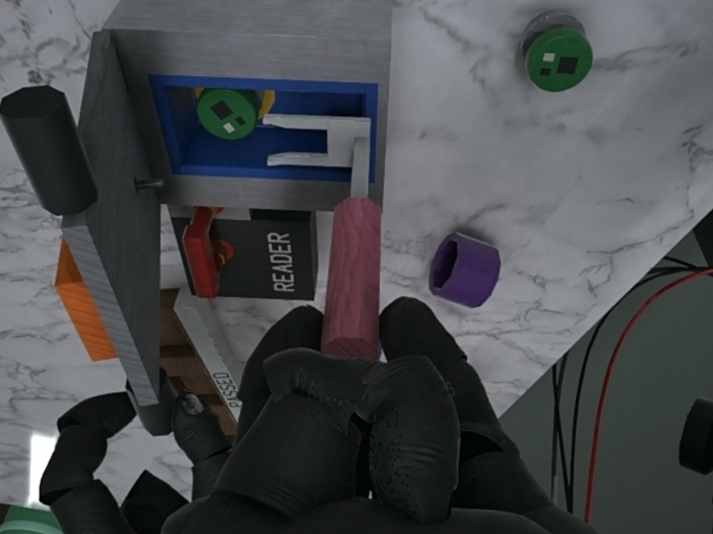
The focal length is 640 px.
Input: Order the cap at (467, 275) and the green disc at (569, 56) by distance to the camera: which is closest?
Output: green disc
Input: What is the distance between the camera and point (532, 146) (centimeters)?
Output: 38.4
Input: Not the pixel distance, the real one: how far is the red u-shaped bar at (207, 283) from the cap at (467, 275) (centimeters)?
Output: 16.2
